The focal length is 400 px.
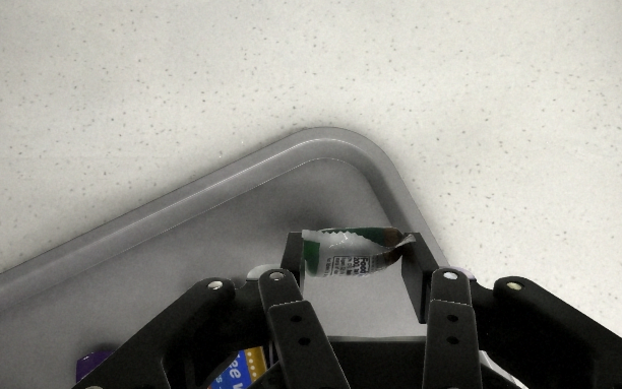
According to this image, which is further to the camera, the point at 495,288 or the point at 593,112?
the point at 593,112

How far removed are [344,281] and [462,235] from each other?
0.313ft

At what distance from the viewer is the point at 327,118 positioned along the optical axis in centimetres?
31.9

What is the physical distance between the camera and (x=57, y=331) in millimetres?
296

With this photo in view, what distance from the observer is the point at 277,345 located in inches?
3.87

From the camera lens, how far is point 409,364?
0.097 m

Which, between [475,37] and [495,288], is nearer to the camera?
[495,288]

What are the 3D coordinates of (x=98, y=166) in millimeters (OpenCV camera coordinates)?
(-166, -23, 321)

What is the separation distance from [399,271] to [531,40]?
0.220 meters

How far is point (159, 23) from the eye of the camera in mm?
341

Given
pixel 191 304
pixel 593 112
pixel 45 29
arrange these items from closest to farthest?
pixel 191 304 < pixel 593 112 < pixel 45 29

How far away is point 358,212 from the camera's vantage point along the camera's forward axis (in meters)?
0.301

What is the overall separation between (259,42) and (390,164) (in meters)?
0.152

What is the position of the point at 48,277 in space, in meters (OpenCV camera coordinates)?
(-0.187, 0.059, 0.295)

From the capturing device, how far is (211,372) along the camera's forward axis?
125mm

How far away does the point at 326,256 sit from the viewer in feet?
0.559

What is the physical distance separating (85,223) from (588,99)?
1.327ft
